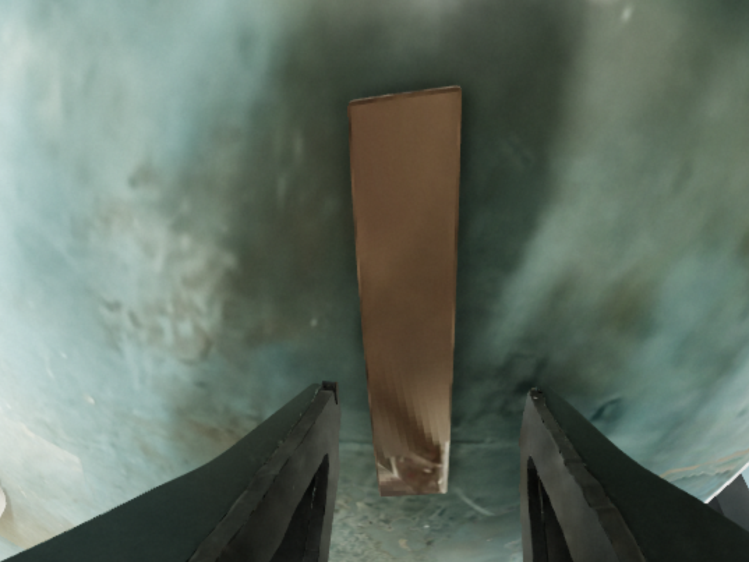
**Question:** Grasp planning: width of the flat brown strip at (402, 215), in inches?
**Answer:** It measures about 0.7 inches.

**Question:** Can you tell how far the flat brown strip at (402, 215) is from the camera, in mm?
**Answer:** Around 87 millimetres.

